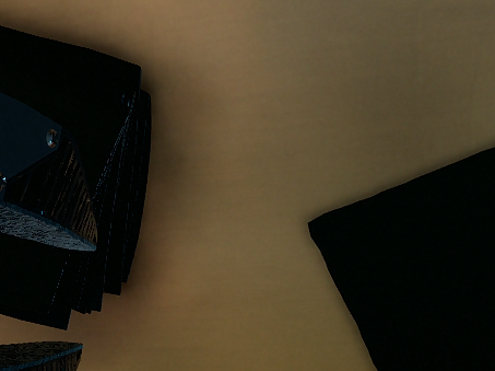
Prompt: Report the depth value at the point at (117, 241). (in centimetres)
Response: approx. 41.1cm

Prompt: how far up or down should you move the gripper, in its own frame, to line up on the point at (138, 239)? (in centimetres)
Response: up 5.0cm

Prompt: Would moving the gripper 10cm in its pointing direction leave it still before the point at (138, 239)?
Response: yes

